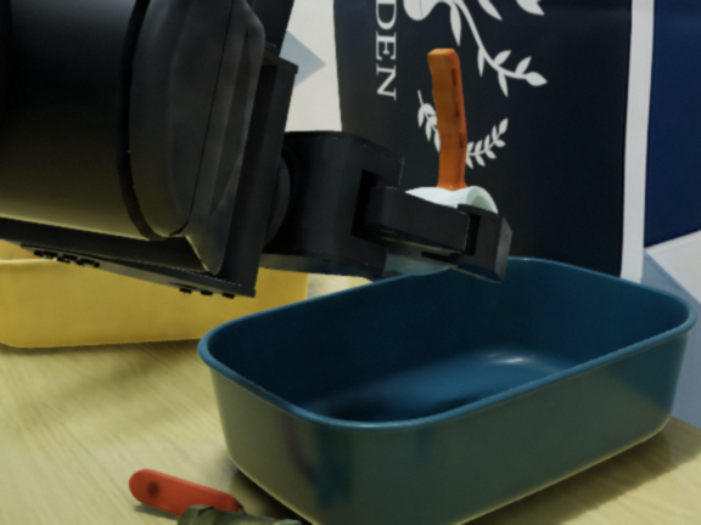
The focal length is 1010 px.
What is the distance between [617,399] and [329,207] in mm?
175

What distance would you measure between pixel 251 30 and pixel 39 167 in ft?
0.279

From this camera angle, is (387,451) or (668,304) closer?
(387,451)

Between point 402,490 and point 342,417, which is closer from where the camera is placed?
point 402,490

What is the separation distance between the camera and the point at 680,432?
0.534 m

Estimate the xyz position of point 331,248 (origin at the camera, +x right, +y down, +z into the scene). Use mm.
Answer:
(-8, -6, 412)

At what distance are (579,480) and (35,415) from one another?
0.308 meters

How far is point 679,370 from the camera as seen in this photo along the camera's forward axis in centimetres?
51.4

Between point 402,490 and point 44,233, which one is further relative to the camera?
point 402,490

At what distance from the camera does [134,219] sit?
0.253 metres

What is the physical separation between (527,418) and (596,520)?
0.059m

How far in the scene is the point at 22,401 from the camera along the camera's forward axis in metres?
0.606

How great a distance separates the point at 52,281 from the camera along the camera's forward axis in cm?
66.4

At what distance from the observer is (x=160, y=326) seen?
0.682 metres

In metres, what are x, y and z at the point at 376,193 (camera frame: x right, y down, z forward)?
(0.011, -0.029, 0.424)

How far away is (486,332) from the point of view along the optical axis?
2.065 ft

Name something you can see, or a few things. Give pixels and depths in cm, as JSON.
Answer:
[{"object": "blue plastic tub", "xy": [318, 430], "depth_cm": 41.5}, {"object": "white plastic ball valve", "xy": [446, 62], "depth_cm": 51.4}]

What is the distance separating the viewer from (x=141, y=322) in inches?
26.75
